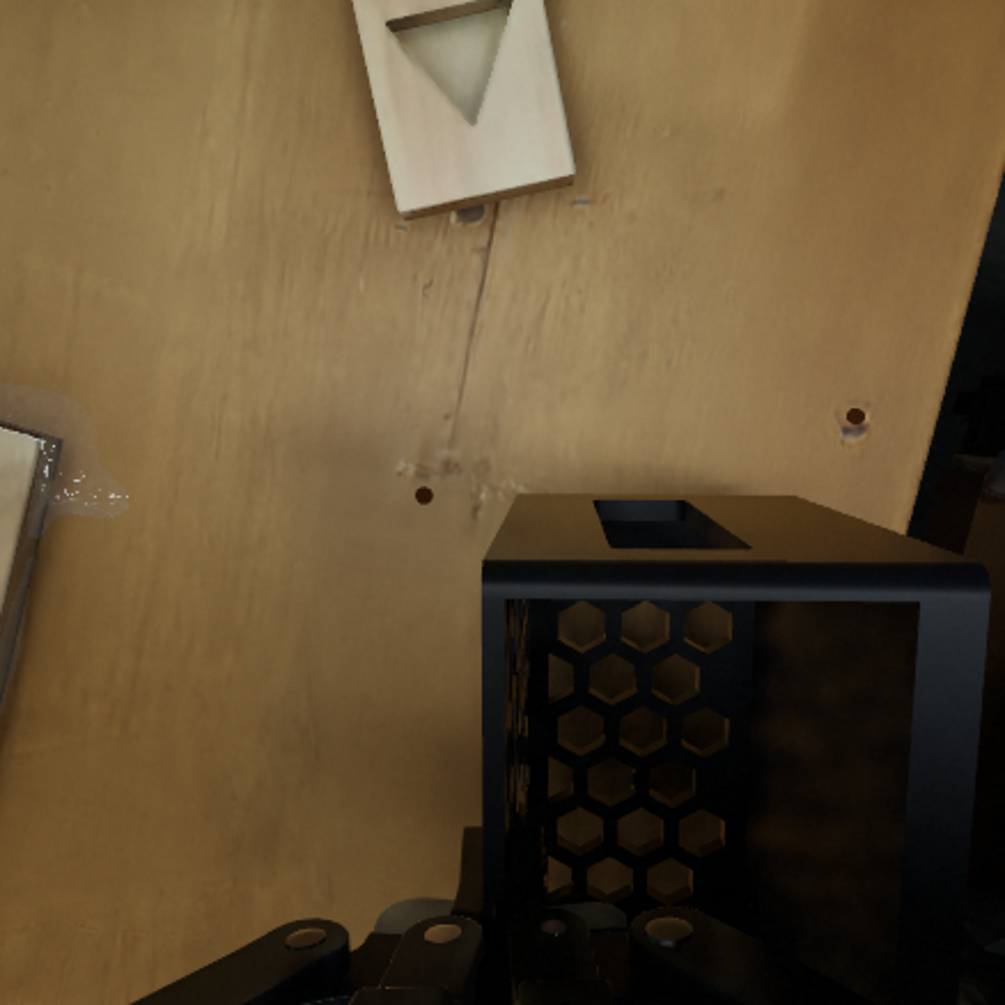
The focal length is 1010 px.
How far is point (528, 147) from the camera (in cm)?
28.7
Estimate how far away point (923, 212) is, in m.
0.302
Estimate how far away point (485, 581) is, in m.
0.157
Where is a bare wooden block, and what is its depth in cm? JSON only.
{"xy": [499, 113], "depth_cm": 28.5}
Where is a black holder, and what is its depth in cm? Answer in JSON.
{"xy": [852, 684], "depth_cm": 19.0}
